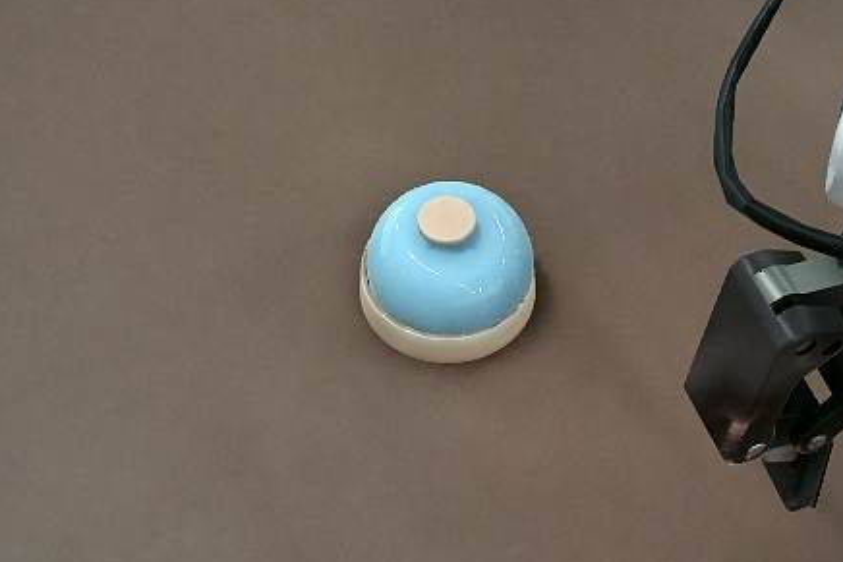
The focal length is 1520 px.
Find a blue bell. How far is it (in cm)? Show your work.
Position in the image: (434, 273)
Endpoints: (447, 182), (447, 363)
Span in pixels = 363 - 182 = 181 px
Physical span ≈ 6.5 cm
Distance from the camera = focal length × physical span / span in pixels = 1520 × 6.5 / 181 = 54.6 cm
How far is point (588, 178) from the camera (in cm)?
59.8
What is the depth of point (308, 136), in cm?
60.2
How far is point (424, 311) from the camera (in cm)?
53.0
